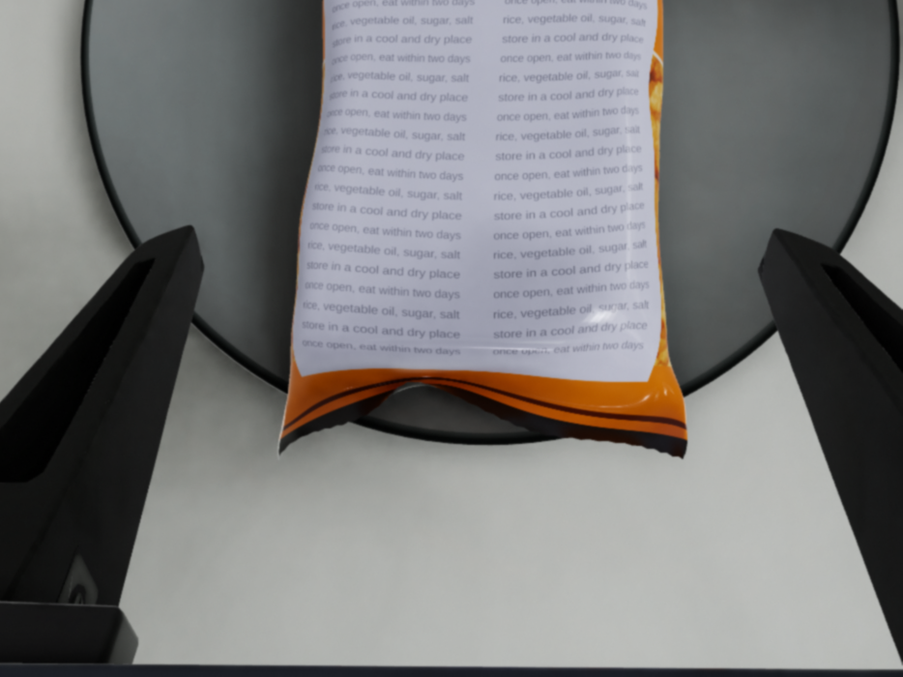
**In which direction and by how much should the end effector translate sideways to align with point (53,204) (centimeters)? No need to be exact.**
About 12 centimeters left.

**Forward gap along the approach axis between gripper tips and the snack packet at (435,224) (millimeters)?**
I'd say 43 millimeters.

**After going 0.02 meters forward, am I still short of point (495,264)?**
yes

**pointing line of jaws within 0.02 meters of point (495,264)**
no

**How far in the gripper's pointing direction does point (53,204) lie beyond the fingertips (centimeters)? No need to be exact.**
Point (53,204): 9 centimeters.

